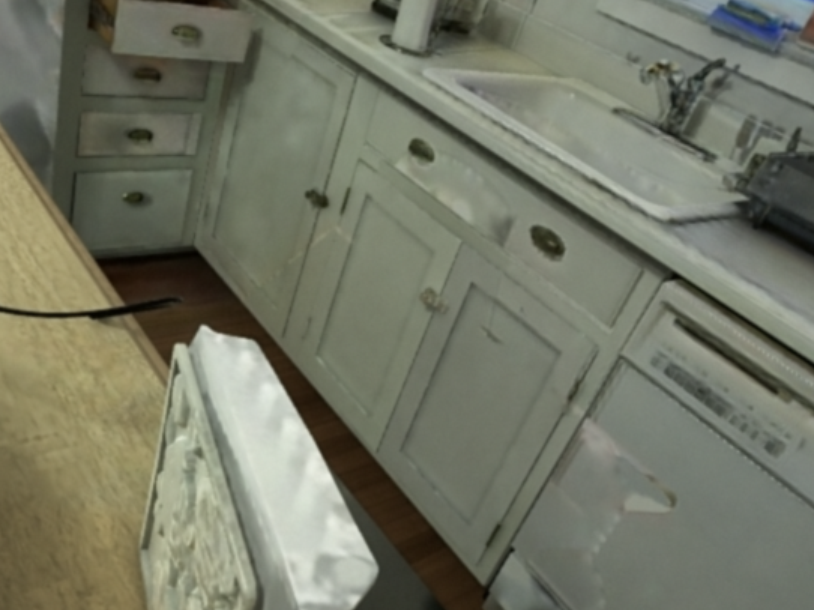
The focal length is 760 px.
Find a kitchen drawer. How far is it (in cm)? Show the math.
Pixel: (122, 215)
Edges: (70, 211), (186, 208)
Size in the image = sqrt((186 - 70)^2 + (211 - 208)^2) = 116 px
Physical size: about 34.7 cm
Depth = focal length * physical size / size in the image = 760 * 34.7 / 116 = 227.3 cm
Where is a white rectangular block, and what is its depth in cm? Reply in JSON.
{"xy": [179, 589], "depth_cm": 36.3}
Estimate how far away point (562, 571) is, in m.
1.384
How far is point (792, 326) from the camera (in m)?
1.004
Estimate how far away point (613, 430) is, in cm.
126.1
